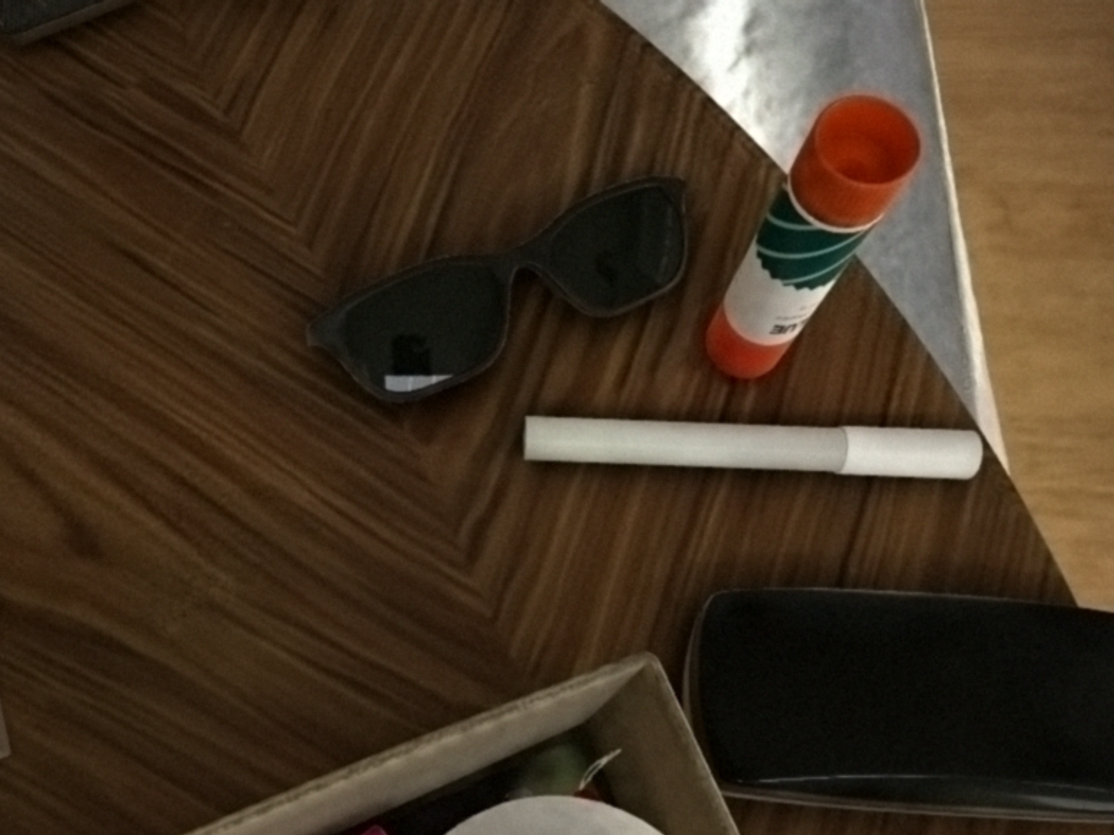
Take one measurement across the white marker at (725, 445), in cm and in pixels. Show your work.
Physical span ≈ 10.3 cm
Edges: (523, 437), (845, 450)
Apparent span = √((845 - 523)² + (450 - 437)²) = 322 px
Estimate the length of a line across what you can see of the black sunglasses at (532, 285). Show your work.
Physical span ≈ 13.0 cm
Edges: (340, 362), (686, 224)
Apparent span = √((686 - 340)² + (362 - 224)²) = 373 px
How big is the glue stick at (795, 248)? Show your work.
Physical span ≈ 7.9 cm
Edges: (739, 333), (892, 104)
Apparent span = √((892 - 739)² + (333 - 104)²) = 275 px
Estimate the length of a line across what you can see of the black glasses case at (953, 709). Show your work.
Physical span ≈ 6.4 cm
Edges: (948, 814), (960, 595)
Apparent span = √((960 - 948)² + (814 - 595)²) = 219 px
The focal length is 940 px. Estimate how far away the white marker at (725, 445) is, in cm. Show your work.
Distance = focal length · physical span / apparent span = 940 · 10.3 / 322 = 30.1 cm
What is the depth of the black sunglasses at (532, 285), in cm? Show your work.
Distance = focal length · physical span / apparent span = 940 · 13.0 / 373 = 32.8 cm
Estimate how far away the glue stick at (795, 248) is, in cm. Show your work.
Distance = focal length · physical span / apparent span = 940 · 7.9 / 275 = 27.0 cm
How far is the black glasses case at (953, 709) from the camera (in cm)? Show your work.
Distance = focal length · physical span / apparent span = 940 · 6.4 / 219 = 27.5 cm
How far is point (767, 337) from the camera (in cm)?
29.4
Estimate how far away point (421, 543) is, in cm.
30.5
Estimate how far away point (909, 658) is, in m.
0.270
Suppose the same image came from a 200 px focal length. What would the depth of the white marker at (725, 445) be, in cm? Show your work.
Distance = focal length · physical span / apparent span = 200 · 10.3 / 322 = 6.4 cm
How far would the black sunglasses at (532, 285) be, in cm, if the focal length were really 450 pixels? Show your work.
Distance = focal length · physical span / apparent span = 450 · 13.0 / 373 = 15.7 cm
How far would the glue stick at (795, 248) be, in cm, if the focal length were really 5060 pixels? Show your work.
Distance = focal length · physical span / apparent span = 5060 · 7.9 / 275 = 145.4 cm
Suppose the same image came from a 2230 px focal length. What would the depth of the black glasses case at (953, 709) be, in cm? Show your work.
Distance = focal length · physical span / apparent span = 2230 · 6.4 / 219 = 65.2 cm
